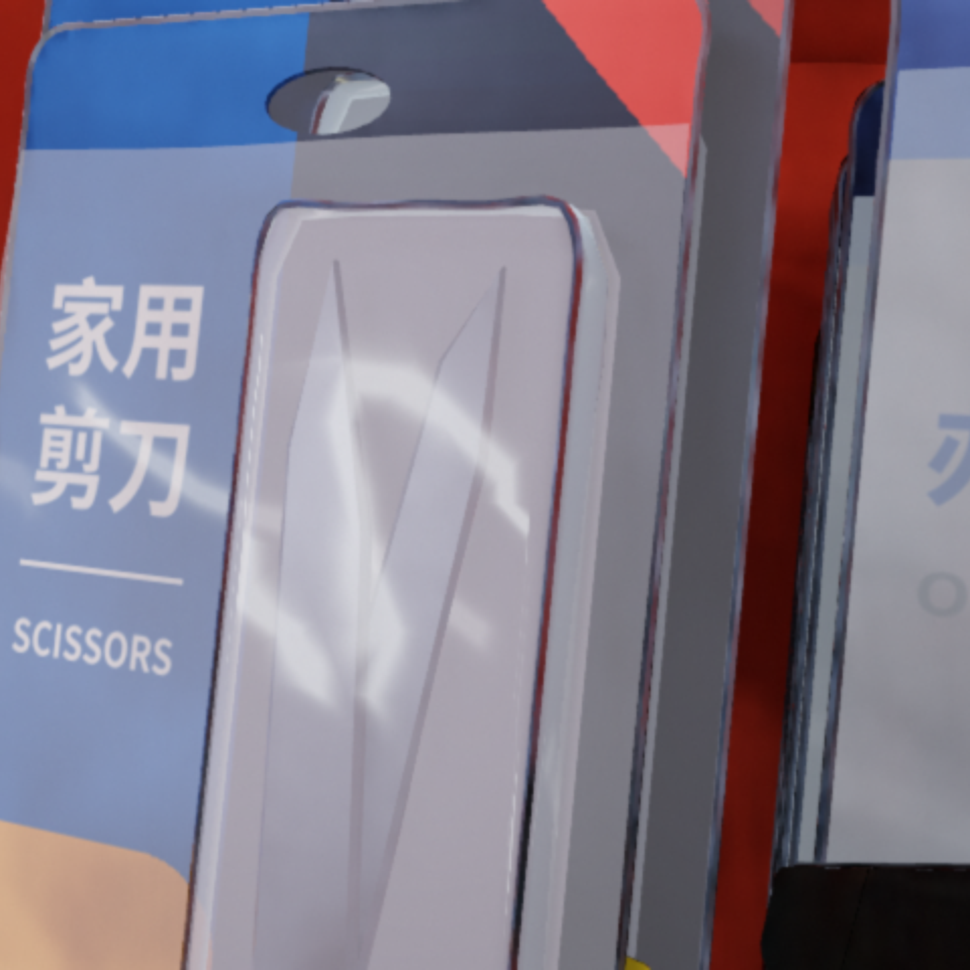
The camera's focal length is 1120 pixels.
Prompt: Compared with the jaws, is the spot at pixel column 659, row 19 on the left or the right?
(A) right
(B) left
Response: A

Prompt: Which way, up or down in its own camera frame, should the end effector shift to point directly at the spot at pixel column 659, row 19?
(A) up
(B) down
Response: A

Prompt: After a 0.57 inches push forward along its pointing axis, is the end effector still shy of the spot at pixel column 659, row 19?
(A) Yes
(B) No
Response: A

